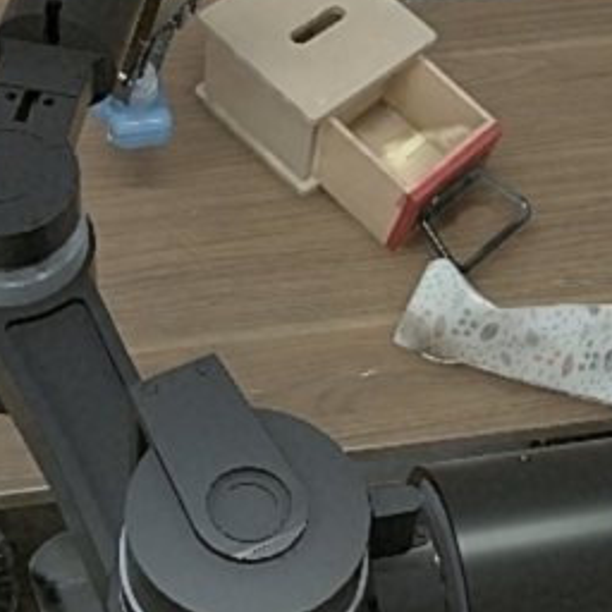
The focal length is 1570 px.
**Question:** I need to know if the surface at <536, 199> is closer than 3.4 feet to the camera. True or false?
**Answer:** false

**Question:** So how far away from us is the white speckled case at <610, 364> in this picture? No need to be exact.
**Answer:** ~4 feet

**Question:** Give an estimate of the distance between the white speckled case at <610, 364> and the wooden box at <335, 46>. No need to be exact.
**Answer:** ~1 foot

**Question:** How far is the surface at <448, 70> from me, looking through this camera? No need to be exact.
**Answer:** ~5 feet

